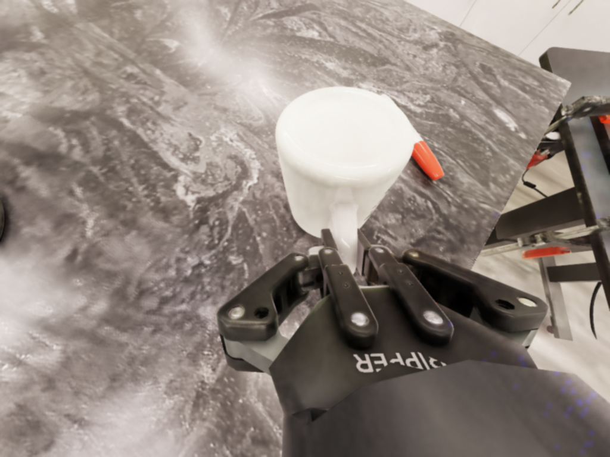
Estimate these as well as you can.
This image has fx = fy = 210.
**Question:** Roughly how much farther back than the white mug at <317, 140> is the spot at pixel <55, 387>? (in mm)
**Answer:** 55 mm

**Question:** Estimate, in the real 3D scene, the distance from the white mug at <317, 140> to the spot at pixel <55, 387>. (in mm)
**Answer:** 324 mm

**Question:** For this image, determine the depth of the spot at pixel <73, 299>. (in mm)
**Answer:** 215 mm

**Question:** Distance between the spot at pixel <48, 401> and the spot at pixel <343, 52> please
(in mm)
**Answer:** 539 mm

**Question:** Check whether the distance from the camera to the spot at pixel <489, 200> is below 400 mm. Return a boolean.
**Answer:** True

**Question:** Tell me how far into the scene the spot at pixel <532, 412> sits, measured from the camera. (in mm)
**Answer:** 29 mm

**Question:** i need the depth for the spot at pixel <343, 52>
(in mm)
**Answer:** 319 mm

